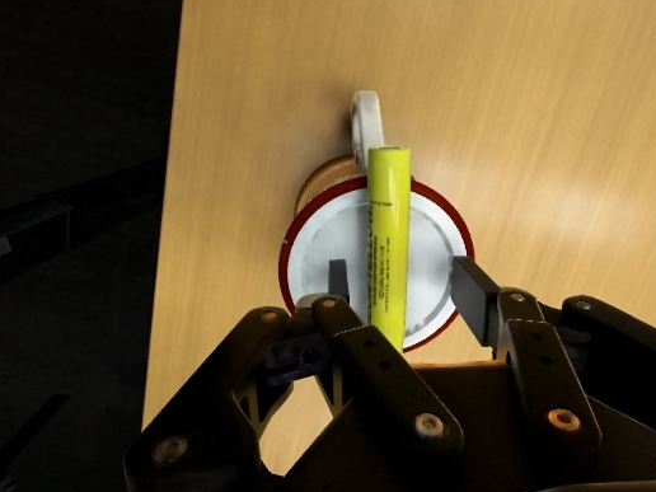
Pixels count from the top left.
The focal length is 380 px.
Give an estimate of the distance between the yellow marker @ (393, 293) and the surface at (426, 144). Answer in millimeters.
128 millimeters

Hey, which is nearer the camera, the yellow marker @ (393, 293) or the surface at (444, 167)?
Looks like the yellow marker @ (393, 293).

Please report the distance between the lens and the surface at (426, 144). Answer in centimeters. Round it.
I'd say 24 centimeters.

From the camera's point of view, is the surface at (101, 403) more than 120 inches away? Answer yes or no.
No.

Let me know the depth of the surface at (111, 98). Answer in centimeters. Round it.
Approximately 92 centimeters.

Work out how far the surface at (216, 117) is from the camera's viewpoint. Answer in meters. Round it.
About 0.24 meters from the camera.

